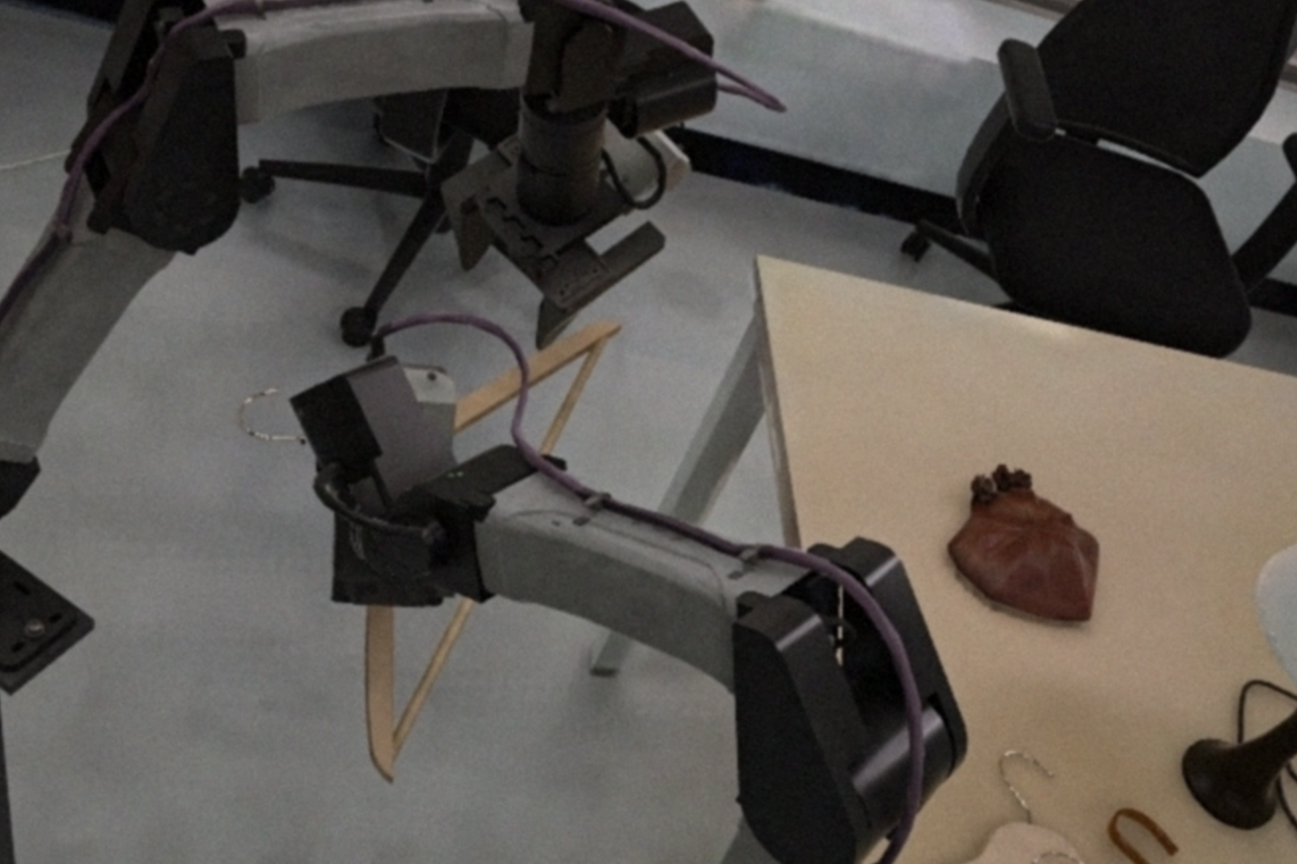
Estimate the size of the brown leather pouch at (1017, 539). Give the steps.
Actual span ≈ 13.6 cm
Opposite edges: (966, 520), (1096, 570)
Span in the image = √((1096 − 966)² + (570 − 520)²) = 139 px
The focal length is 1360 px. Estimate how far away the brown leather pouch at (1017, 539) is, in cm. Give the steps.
Depth = focal length × actual span ÷ span in the image = 1360 × 13.6 ÷ 139 = 133.1 cm
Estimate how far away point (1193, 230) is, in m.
2.507
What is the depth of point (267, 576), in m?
1.983
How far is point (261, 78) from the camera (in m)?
0.730
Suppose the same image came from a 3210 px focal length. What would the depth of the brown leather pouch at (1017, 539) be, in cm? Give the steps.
Depth = focal length × actual span ÷ span in the image = 3210 × 13.6 ÷ 139 = 314.1 cm
